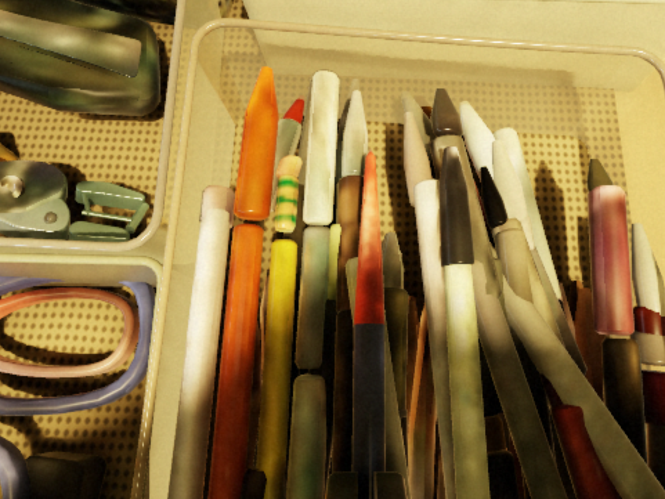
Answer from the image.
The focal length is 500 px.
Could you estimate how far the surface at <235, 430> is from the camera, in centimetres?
13.6 centimetres.
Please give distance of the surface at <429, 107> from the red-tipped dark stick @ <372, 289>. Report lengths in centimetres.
7.9 centimetres.
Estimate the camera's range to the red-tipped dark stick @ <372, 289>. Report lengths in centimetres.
12.9 centimetres.
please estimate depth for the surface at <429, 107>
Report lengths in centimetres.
17.2 centimetres.
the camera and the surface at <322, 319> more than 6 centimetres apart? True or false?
True.
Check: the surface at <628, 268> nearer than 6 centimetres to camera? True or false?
False.
